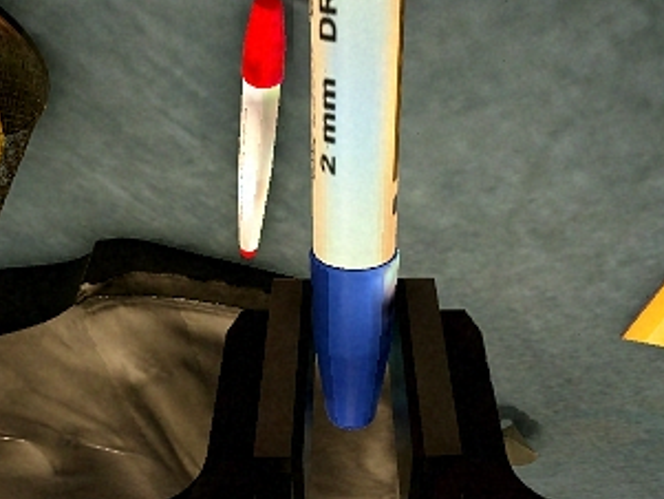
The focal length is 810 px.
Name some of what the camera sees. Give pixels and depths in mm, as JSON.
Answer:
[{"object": "white marker", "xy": [347, 85], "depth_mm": 112}]

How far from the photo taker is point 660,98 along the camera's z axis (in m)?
0.29

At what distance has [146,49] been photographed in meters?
0.30

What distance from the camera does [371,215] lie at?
0.396 feet

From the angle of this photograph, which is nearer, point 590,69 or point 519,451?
point 590,69

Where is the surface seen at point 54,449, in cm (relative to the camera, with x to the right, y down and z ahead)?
(-16.1, 11.5, 46.4)

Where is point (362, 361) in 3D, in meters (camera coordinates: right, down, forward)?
(0.005, 0.018, 0.132)

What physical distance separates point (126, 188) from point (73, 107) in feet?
0.17

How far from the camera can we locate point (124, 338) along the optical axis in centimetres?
40.3

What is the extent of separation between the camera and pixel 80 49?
1.009 feet

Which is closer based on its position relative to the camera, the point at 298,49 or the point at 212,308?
the point at 298,49

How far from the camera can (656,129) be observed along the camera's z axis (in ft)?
1.01

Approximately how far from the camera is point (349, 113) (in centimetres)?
11.3

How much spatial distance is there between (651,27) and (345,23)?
200mm

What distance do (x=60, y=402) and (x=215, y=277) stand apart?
118mm

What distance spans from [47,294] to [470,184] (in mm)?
224

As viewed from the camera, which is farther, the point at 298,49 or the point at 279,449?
the point at 298,49

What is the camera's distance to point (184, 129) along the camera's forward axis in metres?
0.34
